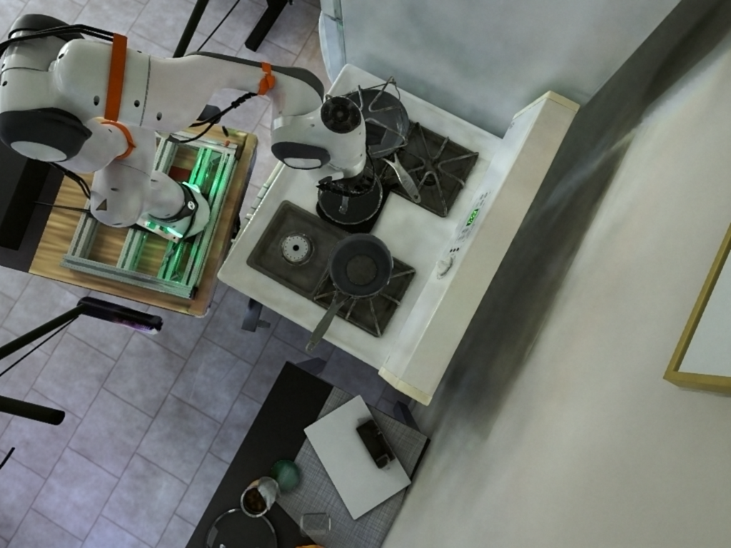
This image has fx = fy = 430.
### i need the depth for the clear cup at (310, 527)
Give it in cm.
Somewhere near 125cm.

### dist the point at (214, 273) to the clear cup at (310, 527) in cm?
Approximately 81cm.

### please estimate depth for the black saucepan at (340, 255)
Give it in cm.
The camera is 117cm from the black saucepan at (340, 255).

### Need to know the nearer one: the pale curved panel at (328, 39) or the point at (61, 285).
Looks like the pale curved panel at (328, 39).

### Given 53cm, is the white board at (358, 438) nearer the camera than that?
No

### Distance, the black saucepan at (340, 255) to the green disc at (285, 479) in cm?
70cm

